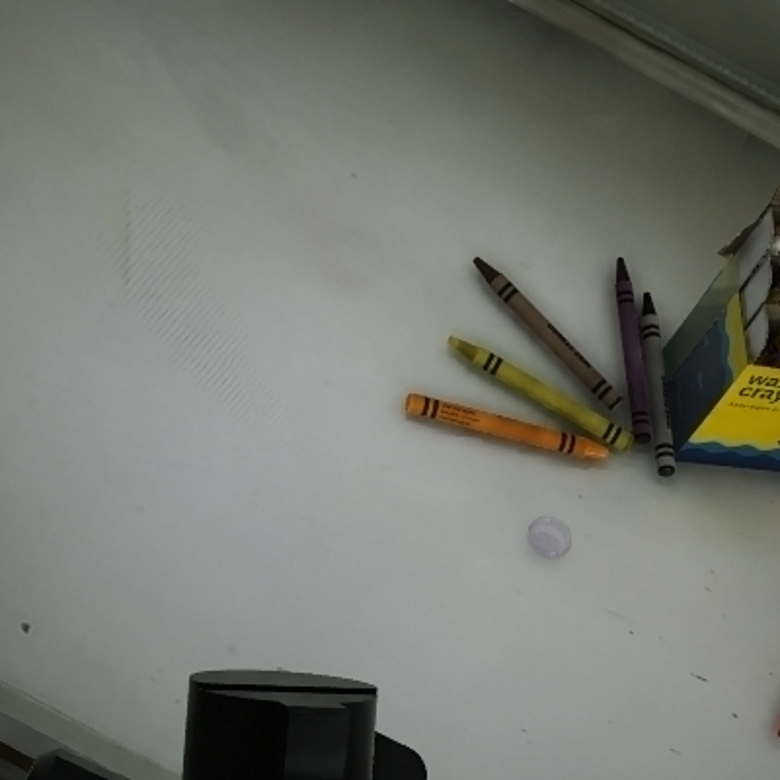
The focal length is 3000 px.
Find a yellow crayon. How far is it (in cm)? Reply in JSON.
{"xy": [490, 359], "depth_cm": 131.3}
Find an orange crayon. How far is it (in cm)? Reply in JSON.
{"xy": [537, 437], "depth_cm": 130.2}
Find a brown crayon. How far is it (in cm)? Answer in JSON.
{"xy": [605, 396], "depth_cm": 132.5}
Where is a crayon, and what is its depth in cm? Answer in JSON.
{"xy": [652, 353], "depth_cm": 134.3}
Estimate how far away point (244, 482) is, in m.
1.252
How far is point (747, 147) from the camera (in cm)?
143.2
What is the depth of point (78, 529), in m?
1.217
